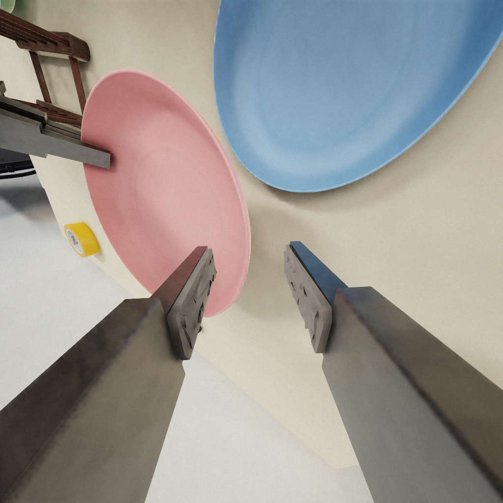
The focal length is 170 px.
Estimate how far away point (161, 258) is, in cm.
20.0
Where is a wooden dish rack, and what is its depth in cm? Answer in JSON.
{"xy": [53, 43], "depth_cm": 25.7}
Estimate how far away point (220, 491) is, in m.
0.307
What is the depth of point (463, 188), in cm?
13.0
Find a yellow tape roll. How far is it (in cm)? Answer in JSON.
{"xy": [82, 237], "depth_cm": 50.5}
